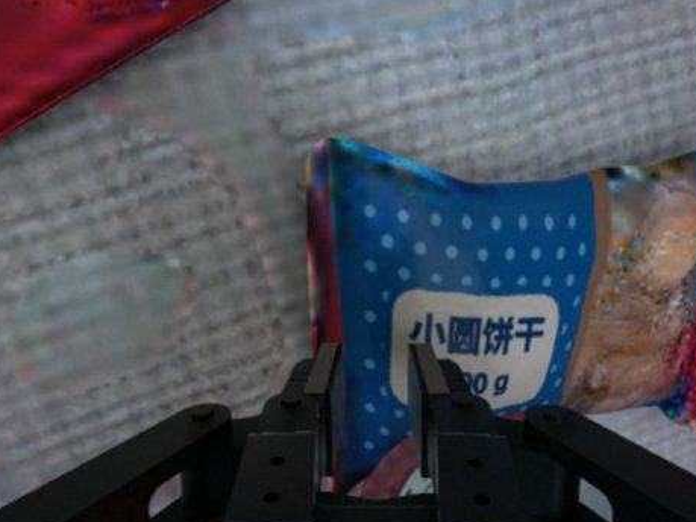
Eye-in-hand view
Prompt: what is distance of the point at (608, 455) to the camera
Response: 9.0 cm.

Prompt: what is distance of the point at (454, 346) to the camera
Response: 17.3 cm.

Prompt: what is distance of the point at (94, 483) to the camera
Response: 8.5 cm.

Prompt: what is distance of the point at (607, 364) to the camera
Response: 20.0 cm.

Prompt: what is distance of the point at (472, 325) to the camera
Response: 17.1 cm.

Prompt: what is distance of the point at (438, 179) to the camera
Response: 16.6 cm.

